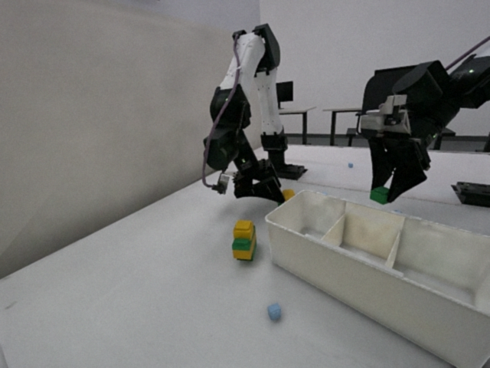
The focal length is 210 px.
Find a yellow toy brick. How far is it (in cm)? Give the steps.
Location: (240, 230)
Edge pixels: (233, 229), (253, 231)
Size in the image = √((253 − 233)² + (231 − 229)²) = 20 px
True size ≈ 3.7 cm
Distance from the camera = focal length × true size / size in the image = 210 × 3.7 / 20 = 38.9 cm
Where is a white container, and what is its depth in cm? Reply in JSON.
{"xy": [344, 251], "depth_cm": 26.8}
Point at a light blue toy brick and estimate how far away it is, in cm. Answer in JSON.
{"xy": [272, 308], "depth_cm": 29.0}
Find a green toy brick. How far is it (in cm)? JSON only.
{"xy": [240, 241], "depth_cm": 37.2}
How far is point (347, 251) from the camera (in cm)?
26.6
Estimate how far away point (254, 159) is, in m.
0.512
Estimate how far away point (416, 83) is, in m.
0.364
